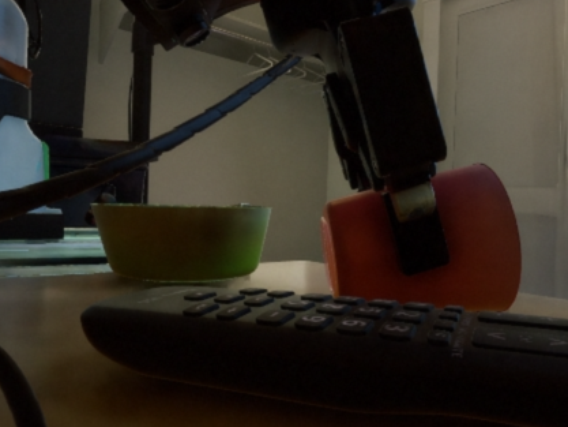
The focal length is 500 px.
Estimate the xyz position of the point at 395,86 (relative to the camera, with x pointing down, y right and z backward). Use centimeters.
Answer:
(-4.6, 4.1, -18.2)

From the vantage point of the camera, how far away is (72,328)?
207mm

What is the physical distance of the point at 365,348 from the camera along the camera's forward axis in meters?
0.111

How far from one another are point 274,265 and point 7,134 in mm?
313

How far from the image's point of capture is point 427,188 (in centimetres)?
19.8

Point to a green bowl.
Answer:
[195, 236]

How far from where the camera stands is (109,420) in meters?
0.120

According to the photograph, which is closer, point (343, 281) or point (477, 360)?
point (477, 360)

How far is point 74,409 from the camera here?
126 mm

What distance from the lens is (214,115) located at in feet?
1.160

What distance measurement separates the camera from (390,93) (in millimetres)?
182

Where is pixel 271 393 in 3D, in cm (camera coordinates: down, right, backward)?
(4.4, -0.3, -12.4)

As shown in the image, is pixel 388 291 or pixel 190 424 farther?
pixel 388 291

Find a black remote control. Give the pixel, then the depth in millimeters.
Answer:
[386, 349], 109 millimeters

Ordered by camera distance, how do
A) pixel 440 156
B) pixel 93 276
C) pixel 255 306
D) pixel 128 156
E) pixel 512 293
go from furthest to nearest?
pixel 93 276
pixel 128 156
pixel 512 293
pixel 440 156
pixel 255 306

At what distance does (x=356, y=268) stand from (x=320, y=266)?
21.3 centimetres

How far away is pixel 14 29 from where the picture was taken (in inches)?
21.45

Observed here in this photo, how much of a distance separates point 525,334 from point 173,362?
0.087 metres

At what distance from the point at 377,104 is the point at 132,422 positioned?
129mm
